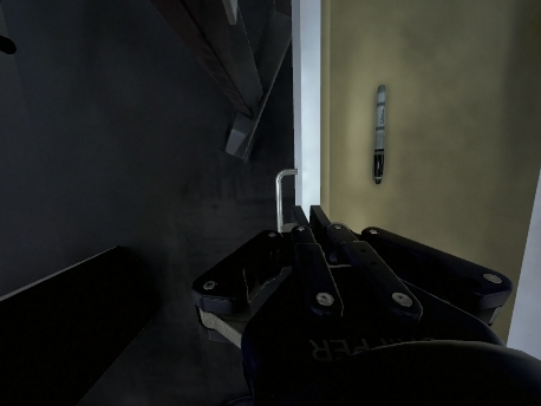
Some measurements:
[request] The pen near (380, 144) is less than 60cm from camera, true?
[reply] yes
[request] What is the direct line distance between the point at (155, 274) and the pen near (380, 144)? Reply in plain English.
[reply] The point at (155, 274) and the pen near (380, 144) sit about 113cm from each other.
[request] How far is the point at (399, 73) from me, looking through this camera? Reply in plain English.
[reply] The range from the camera to the point at (399, 73) is 30cm.
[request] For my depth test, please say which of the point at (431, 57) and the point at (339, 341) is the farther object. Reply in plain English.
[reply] In terms of distance to the camera, between the point at (431, 57) and the point at (339, 341) the larger belongs to the point at (431, 57).
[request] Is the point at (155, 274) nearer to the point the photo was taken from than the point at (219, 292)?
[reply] no
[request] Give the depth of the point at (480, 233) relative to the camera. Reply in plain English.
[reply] The scene depth at the point at (480, 233) is 33cm.
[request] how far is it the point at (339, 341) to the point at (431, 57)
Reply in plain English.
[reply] In the real scene, the point at (339, 341) and the point at (431, 57) are separated by 39cm, point to point.
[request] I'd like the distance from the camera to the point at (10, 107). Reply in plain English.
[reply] The distance from the camera to the point at (10, 107) comes out to 91cm.
